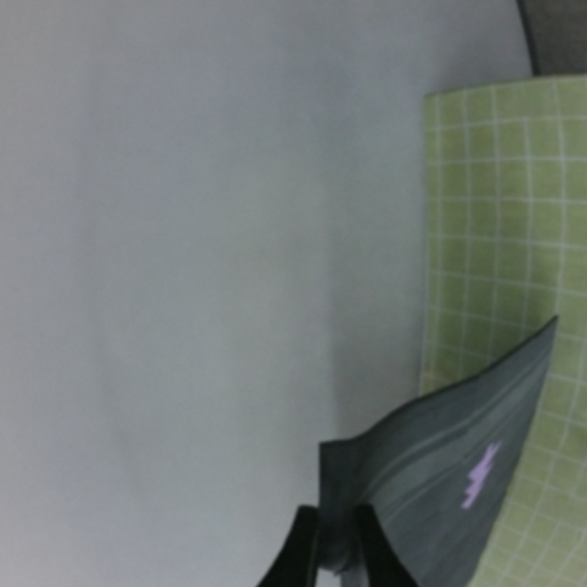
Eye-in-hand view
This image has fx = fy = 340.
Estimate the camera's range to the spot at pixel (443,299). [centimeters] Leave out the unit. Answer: 41
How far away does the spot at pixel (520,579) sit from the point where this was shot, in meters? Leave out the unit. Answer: 0.30
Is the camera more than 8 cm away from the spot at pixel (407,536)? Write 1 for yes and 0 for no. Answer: 1
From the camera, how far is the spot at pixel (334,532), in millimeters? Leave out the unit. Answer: 89
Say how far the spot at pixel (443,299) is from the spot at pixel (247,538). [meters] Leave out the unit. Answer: 0.37
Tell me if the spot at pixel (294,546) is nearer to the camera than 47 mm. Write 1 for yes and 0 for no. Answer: 0
